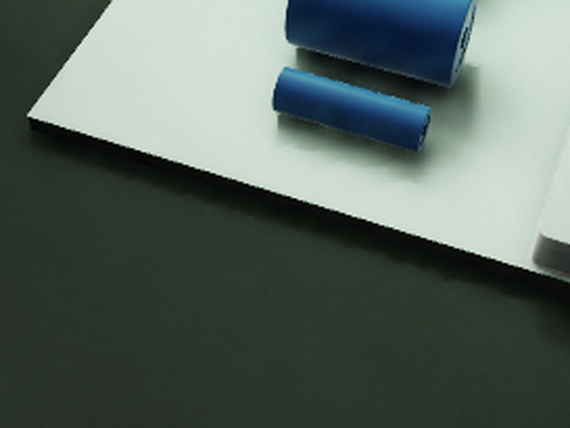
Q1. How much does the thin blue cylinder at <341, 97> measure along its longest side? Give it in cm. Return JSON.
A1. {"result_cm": 5.0}

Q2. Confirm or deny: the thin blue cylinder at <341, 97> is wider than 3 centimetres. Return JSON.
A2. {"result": false}

